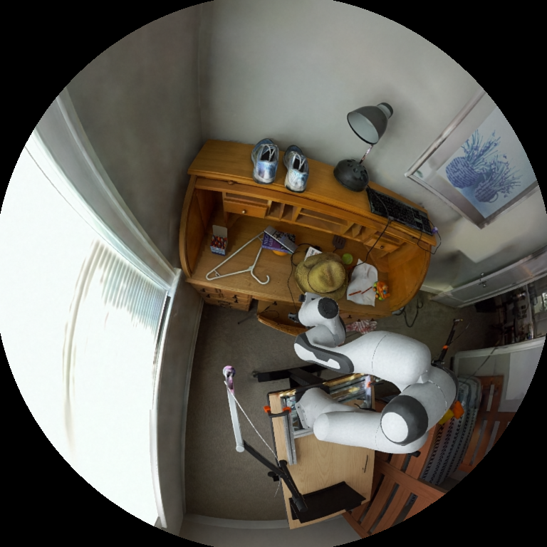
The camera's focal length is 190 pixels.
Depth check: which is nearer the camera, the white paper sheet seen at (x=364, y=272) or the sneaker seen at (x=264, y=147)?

the sneaker

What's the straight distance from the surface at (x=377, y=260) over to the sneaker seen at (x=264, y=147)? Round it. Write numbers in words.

ninety-seven centimetres

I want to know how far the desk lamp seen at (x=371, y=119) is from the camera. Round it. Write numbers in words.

thirty-four centimetres

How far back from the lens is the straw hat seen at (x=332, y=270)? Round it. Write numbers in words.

ninety-three centimetres

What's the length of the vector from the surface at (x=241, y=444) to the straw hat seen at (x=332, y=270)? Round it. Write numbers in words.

eighty-four centimetres

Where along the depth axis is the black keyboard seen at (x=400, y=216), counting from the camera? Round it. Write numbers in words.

seventy-three centimetres

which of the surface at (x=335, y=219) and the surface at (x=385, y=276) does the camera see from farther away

the surface at (x=385, y=276)

